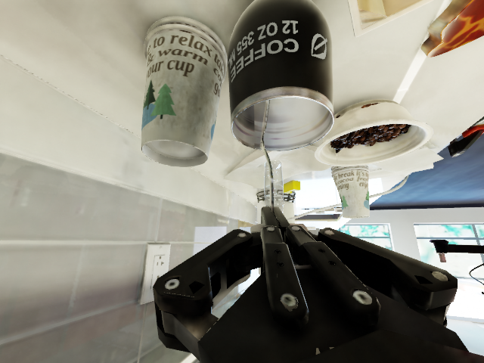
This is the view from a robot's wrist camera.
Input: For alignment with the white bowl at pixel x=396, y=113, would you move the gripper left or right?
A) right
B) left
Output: A
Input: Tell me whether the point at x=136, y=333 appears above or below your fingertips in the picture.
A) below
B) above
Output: A
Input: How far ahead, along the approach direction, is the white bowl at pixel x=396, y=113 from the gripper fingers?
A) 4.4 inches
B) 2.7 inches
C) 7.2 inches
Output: A
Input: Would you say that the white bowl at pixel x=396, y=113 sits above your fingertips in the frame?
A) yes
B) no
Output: A
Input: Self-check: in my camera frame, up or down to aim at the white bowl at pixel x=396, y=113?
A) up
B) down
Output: A
